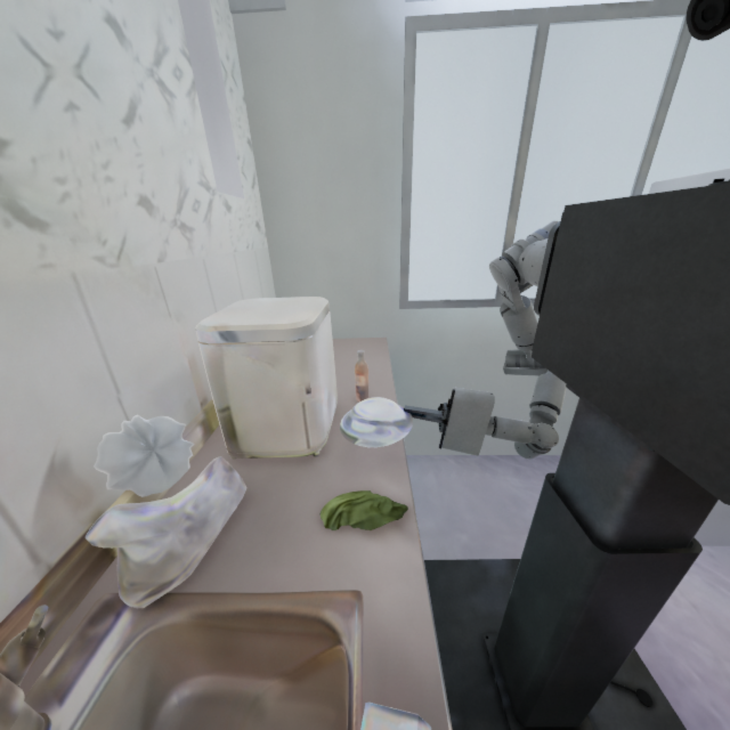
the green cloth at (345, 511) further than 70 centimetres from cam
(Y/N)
N

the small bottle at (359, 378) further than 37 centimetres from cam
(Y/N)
Y

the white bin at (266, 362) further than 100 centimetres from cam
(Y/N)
N

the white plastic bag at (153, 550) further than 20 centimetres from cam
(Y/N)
Y

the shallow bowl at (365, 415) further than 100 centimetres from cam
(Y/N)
N

